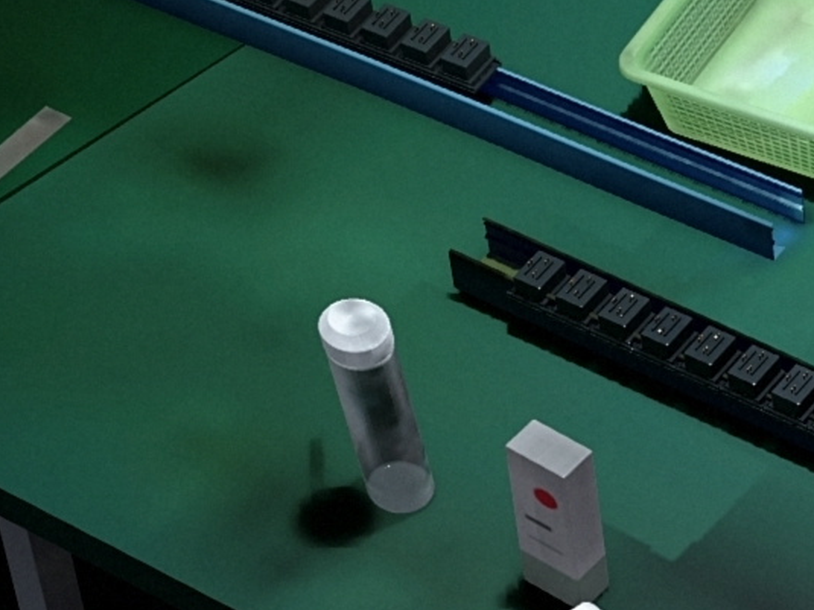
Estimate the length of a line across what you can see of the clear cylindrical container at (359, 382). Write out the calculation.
Physical span: about 5.5 cm
Edge pixels: (345, 415), (409, 397)
Apparent span = sqrt((409 - 345)^2 + (415 - 397)^2) = 66 px
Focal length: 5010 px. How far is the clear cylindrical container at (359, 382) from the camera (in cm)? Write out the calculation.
Distance = focal length * physical span / apparent span = 5010 * 5.5 / 66 = 417.5 cm
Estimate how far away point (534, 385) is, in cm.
422.6
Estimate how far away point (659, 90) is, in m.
4.392
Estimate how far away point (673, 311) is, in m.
4.185
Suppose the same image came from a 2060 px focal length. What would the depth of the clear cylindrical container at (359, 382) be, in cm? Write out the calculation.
Distance = focal length * physical span / apparent span = 2060 * 5.5 / 66 = 171.7 cm
